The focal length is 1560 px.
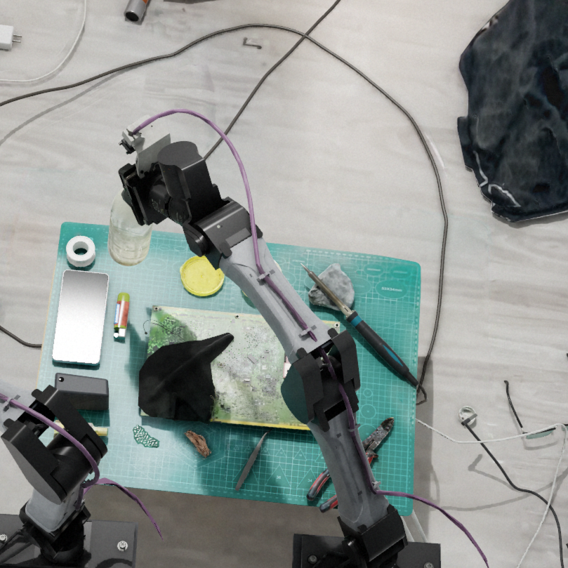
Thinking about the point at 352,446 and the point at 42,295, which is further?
the point at 42,295

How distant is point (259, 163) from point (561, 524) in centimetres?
86.0

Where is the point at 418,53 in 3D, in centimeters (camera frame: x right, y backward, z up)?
(26.5, -306.1, 45.3)

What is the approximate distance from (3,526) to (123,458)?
21.1 centimetres

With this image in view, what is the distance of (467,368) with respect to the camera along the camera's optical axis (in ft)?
9.126

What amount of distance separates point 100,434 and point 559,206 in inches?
40.37

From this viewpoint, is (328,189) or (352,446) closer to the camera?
(352,446)

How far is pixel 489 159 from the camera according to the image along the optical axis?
2.936 meters

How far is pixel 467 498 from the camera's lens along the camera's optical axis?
267.7cm

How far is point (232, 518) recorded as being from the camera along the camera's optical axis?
2.621 metres

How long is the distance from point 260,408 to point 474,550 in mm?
492

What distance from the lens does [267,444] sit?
7.962 ft

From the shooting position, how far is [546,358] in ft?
9.203

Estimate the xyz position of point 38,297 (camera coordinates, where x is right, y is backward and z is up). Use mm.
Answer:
(-436, -2759, -24)

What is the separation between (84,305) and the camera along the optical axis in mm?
2481

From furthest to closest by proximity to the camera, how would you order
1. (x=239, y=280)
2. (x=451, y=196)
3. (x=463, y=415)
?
(x=451, y=196)
(x=463, y=415)
(x=239, y=280)

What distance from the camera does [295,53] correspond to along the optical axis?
119.42 inches
